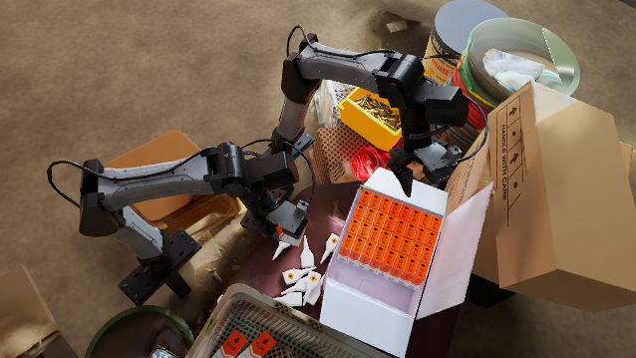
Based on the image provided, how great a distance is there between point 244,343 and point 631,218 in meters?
0.854

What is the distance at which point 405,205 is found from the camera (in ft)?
3.413

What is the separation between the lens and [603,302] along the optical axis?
81.0 cm

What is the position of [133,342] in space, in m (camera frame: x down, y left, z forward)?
(0.414, 0.468, 1.126)

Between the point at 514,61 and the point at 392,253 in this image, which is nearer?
the point at 392,253

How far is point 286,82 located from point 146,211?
2.129 feet

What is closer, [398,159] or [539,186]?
[539,186]

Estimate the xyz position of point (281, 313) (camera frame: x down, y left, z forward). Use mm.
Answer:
(291, 79, 962)

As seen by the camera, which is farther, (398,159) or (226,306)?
(226,306)

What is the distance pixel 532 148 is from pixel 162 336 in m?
0.972

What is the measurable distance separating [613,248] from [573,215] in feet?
0.299

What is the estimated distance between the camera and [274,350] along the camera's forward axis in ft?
3.516

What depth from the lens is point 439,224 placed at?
1.023m

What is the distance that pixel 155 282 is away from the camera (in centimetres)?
111.4

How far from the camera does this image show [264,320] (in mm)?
1057

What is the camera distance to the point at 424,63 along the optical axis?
1549mm

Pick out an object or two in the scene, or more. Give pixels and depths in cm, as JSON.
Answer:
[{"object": "glue tube", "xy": [308, 262], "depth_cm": 116.8}, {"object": "brown carton", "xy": [553, 192], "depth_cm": 78.0}, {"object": "white cardboard container", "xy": [368, 317], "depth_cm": 90.9}]

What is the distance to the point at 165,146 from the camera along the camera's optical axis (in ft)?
4.622
